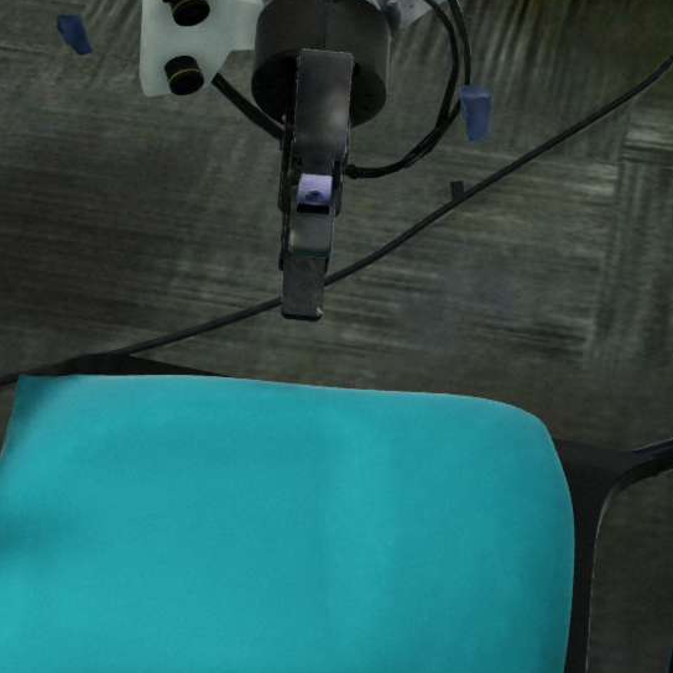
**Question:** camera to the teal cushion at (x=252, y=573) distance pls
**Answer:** about 43.9 in

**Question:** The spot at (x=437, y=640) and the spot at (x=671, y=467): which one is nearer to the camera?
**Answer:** the spot at (x=437, y=640)

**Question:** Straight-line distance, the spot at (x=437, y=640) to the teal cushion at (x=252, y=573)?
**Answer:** about 3.7 in

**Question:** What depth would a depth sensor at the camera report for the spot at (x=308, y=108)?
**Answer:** about 47.3 in

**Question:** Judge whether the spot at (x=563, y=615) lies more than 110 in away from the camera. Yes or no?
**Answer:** no

